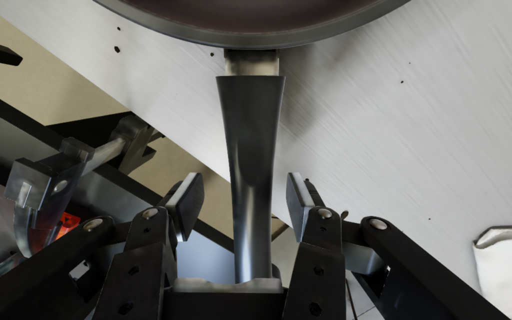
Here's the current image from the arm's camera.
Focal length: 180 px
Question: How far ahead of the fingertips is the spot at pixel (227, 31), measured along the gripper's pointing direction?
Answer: 1.1 inches

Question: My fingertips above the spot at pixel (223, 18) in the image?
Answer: no

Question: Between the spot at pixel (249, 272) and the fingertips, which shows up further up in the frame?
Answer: the fingertips

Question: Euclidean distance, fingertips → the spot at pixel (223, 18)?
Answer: 4.5 inches

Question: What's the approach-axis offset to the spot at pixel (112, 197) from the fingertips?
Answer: 0.7 inches

